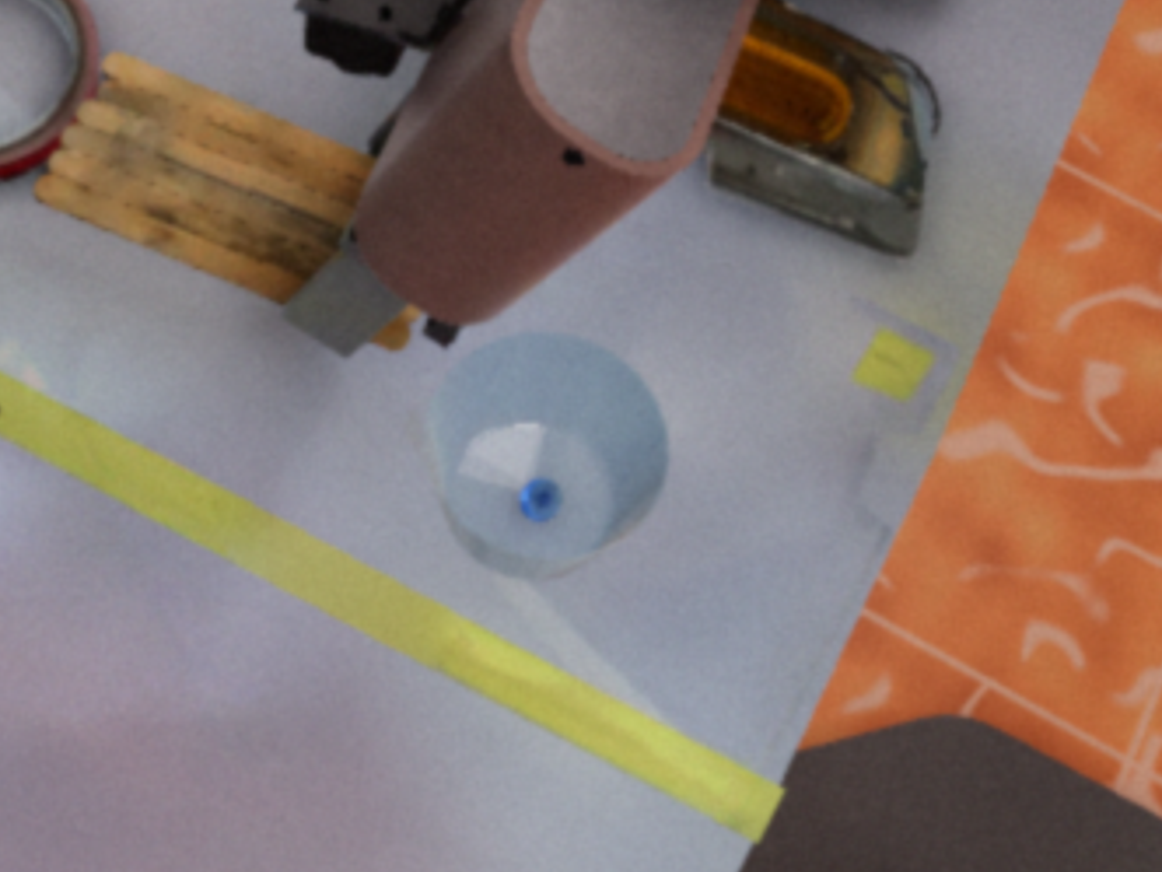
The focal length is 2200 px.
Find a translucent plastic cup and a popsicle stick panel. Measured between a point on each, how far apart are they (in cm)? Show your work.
Translucent plastic cup: pixel (568, 492), depth ≈ 64.5 cm
Popsicle stick panel: pixel (267, 215), depth ≈ 62.2 cm
Gap in the image plane ≈ 11.8 cm
Depth gap = 64.5 - 62.2 = 2.3 cm
Straight-line distance = √(gap in the image plane² + depth gap²) = √(11.8² + 2.3²) = 12.0 cm
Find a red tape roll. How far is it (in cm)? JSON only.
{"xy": [68, 15], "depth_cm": 68.8}
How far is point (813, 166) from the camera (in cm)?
70.2
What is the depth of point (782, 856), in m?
1.341
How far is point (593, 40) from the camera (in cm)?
46.3
